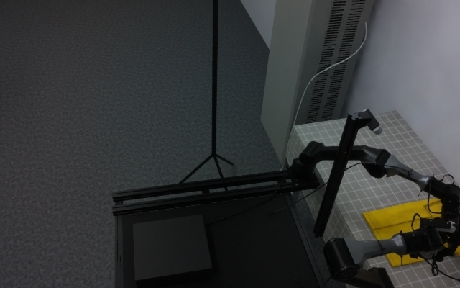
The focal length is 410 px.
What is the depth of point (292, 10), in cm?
233.2
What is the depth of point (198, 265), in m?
1.400
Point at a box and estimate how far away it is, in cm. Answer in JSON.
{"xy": [170, 250], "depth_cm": 143.9}
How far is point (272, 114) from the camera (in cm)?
290.6
